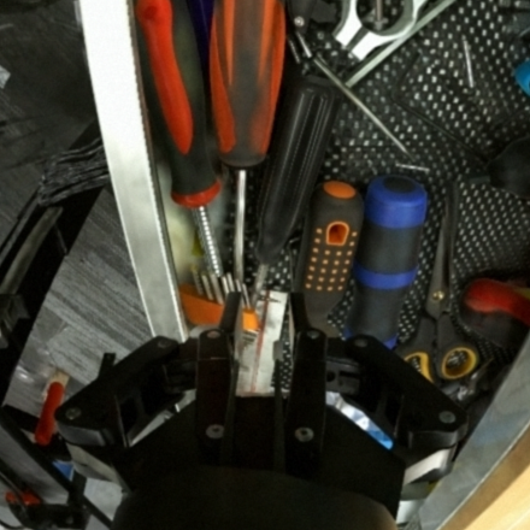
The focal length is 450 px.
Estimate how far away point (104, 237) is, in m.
1.147
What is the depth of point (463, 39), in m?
0.185
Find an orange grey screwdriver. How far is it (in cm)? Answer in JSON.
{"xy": [243, 82], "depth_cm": 17.0}
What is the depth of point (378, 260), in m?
0.232
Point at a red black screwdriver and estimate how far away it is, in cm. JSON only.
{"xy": [188, 163], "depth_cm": 20.4}
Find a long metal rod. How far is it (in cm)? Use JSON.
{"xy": [388, 47], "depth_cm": 18.4}
